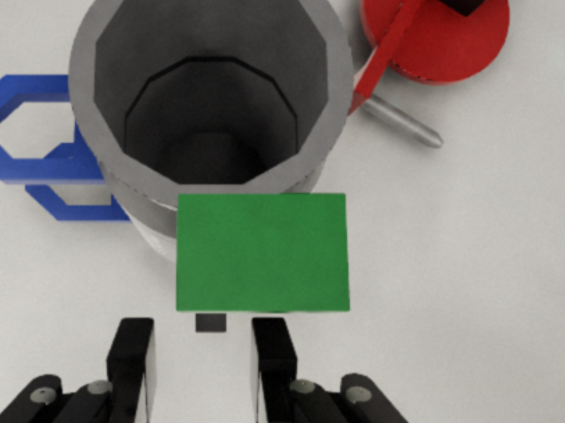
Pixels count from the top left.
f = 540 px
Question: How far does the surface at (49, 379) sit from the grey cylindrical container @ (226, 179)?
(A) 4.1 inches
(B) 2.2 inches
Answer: A

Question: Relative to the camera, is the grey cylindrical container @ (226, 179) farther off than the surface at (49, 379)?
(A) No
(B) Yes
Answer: B

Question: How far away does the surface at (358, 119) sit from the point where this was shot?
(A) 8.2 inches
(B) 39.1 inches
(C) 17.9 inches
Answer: A

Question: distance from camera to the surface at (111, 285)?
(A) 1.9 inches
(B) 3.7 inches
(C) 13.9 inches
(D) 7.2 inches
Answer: D

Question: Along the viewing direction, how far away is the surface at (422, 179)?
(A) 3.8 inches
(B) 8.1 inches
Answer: B

